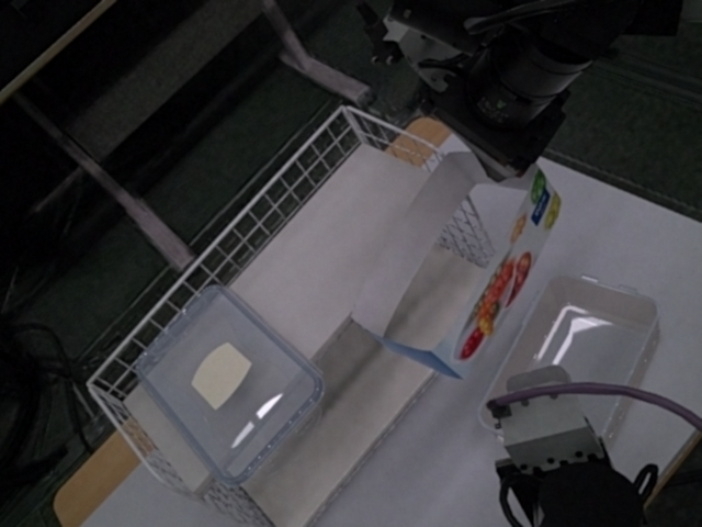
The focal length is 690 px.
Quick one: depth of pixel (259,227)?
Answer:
2.02 m.
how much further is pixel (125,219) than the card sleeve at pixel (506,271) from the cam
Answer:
1.78 m.
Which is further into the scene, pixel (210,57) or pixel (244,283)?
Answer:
Pixel (210,57).
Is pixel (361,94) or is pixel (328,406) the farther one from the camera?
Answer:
Pixel (361,94).
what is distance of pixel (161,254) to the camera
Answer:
2.14 m.
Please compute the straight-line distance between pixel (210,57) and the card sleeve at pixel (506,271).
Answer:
1.85 m.
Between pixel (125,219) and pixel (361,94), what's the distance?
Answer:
0.89 m.
